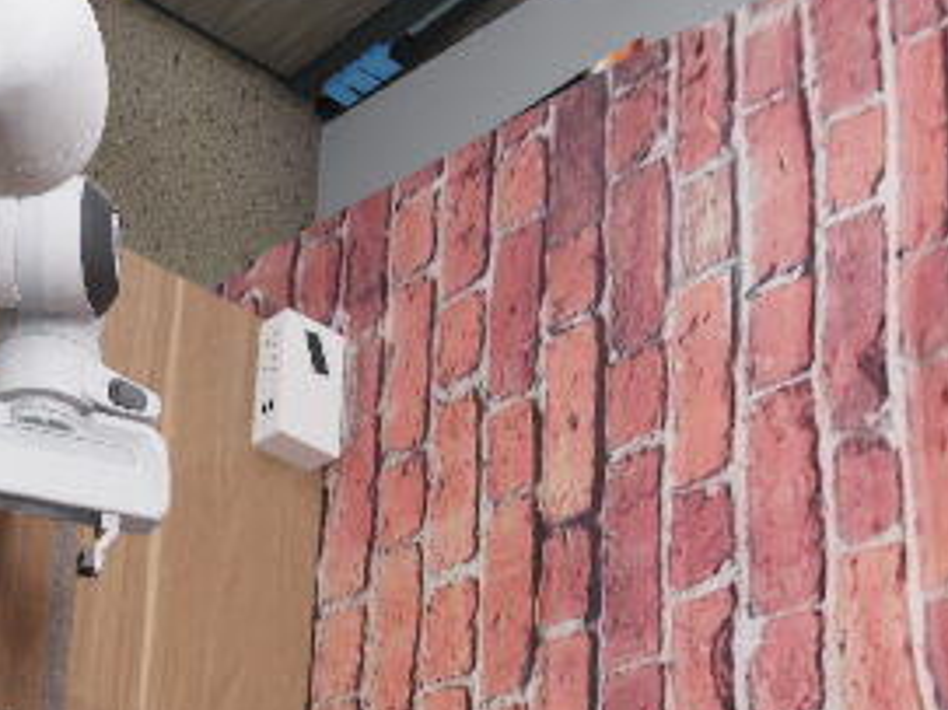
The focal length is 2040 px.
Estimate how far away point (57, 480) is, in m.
1.496
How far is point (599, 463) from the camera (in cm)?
170.3
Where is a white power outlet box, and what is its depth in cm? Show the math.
Position in the image: (285, 400)
Edges: (293, 465), (304, 318)
Size in the image = sqrt((304 - 293)^2 + (465 - 318)^2) = 147 px
True size ≈ 14.5 cm
Distance from the camera = focal length * true size / size in the image = 2040 * 14.5 / 147 = 201.2 cm
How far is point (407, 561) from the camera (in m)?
1.860
